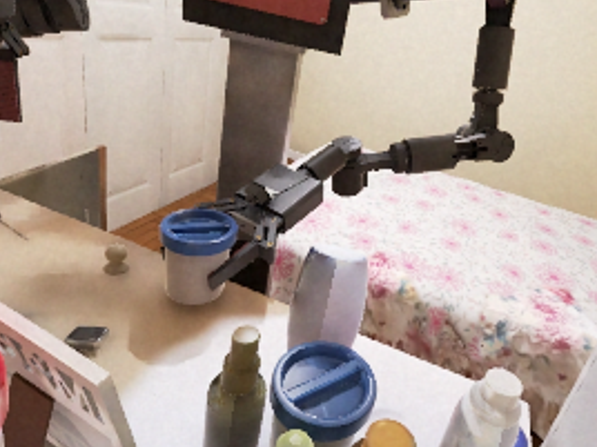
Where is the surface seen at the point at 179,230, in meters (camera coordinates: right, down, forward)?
(-0.132, 0.004, 0.529)

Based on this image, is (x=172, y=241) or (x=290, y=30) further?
(x=290, y=30)

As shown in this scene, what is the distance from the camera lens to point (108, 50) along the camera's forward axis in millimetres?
2012

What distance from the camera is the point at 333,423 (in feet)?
1.047

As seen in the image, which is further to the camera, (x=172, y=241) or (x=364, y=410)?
(x=172, y=241)

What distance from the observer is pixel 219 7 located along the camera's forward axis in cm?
82.0

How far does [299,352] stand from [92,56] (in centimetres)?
198.9

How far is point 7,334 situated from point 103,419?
0.257 ft

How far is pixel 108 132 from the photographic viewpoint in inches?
86.32

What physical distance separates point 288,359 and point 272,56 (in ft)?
2.198

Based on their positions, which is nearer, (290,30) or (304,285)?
(304,285)

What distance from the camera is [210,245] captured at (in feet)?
1.670

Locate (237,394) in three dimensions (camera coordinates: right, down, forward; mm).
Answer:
(-38, 118, 321)

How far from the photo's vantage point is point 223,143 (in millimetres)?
964

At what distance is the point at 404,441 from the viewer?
0.281m

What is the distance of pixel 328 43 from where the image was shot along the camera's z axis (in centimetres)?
82.1

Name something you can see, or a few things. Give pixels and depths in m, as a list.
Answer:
- jar (190, 276): 0.532 m

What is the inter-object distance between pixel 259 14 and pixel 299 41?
0.292 feet
